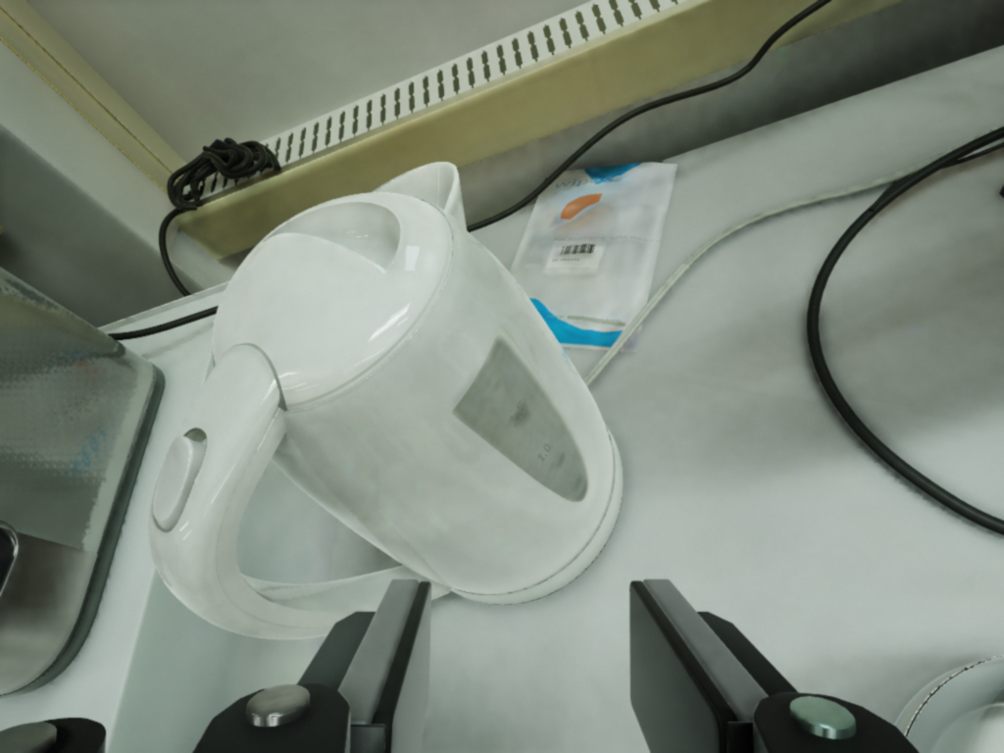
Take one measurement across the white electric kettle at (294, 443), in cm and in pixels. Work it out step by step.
Actual size: about 16.6 cm
Edge pixels: (151, 498), (560, 344)
Size in pixels = sqrt((560 - 151)^2 + (498 - 344)^2) = 437 px
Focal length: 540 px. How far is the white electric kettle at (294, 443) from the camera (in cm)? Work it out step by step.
Distance = focal length * actual size / size in pixels = 540 * 16.6 / 437 = 20.5 cm
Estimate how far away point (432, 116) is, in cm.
41.4
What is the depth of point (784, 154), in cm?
45.9
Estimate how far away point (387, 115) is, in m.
0.429
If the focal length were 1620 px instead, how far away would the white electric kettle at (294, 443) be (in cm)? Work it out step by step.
Distance = focal length * actual size / size in pixels = 1620 * 16.6 / 437 = 61.5 cm
